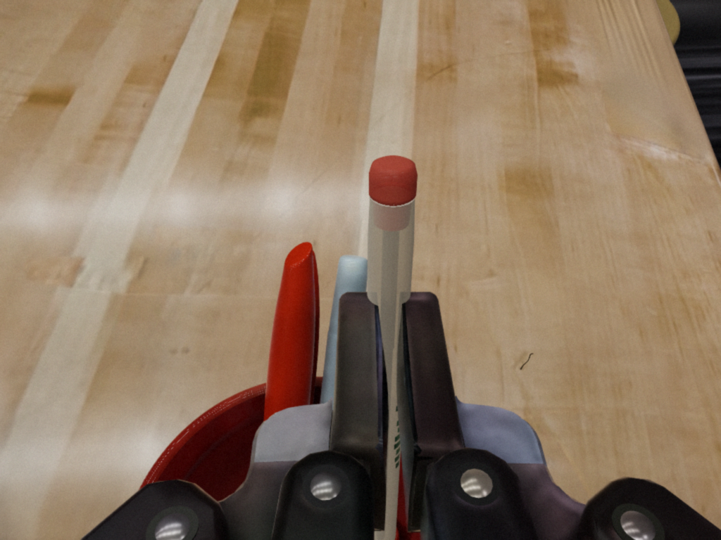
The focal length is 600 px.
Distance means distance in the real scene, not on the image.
need distance the spot at (x=447, y=479) to the spot at (x=493, y=497)
0.6 centimetres
need distance the spot at (x=136, y=512) to the spot at (x=441, y=394)
Options: 4.5 centimetres | 2.9 centimetres
4.5 centimetres
need distance the spot at (x=305, y=262) to the spot at (x=224, y=504)
Options: 7.9 centimetres | 12.1 centimetres | 18.5 centimetres
7.9 centimetres
Which lies at the greater depth: the spot at (x=305, y=262) or the spot at (x=448, y=458)?
Options: the spot at (x=305, y=262) | the spot at (x=448, y=458)
the spot at (x=305, y=262)
The spot at (x=136, y=512) is how far from the camera?
Options: 15.8 centimetres | 7.2 centimetres
7.2 centimetres
